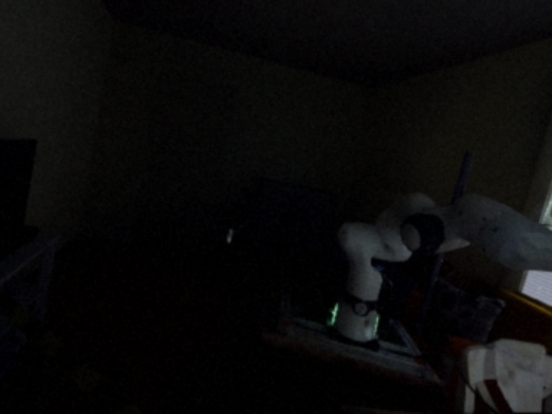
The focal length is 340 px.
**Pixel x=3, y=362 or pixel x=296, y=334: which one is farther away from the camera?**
Pixel x=3, y=362

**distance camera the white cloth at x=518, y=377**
1.12 m

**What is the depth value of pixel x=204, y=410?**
1.78 m

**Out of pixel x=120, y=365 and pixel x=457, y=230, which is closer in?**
Pixel x=457, y=230

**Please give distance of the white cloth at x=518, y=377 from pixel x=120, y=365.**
1.82 m

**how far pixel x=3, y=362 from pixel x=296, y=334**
1.33 m

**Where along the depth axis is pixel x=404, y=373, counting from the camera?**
1.22 m

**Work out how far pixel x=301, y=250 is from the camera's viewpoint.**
1.58 m

